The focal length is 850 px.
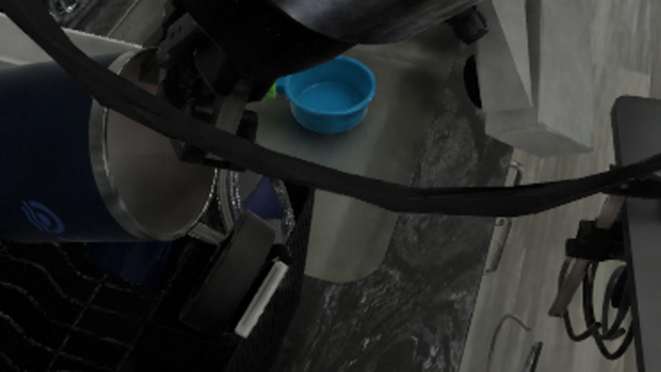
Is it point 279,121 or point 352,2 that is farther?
point 279,121

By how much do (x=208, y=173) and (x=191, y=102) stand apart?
114 mm

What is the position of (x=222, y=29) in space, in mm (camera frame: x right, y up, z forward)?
(-35, 50, 272)

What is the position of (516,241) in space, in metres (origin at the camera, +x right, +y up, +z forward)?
(0.415, -0.124, 1.952)

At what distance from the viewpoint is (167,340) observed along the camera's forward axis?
0.509 metres

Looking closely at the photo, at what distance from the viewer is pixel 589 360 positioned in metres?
1.745

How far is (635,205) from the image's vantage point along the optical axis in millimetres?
890

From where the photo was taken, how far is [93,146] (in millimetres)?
350

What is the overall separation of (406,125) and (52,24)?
2.855ft

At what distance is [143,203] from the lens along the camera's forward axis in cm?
43.0

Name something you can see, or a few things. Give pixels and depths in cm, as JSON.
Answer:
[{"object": "black round lid", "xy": [203, 308], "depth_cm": 49.3}]

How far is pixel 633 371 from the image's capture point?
5.693 ft

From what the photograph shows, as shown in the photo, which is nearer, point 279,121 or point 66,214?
point 66,214

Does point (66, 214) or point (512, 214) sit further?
point (66, 214)

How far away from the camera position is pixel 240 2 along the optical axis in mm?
255

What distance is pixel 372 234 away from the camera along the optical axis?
0.979 meters

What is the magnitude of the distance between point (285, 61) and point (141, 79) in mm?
141
